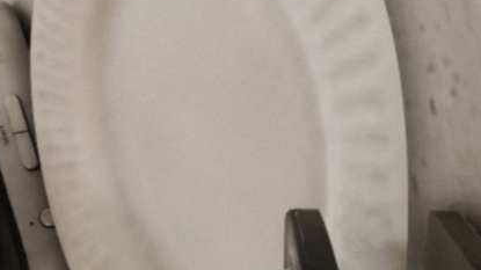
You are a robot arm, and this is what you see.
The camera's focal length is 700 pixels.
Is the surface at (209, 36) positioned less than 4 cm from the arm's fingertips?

no

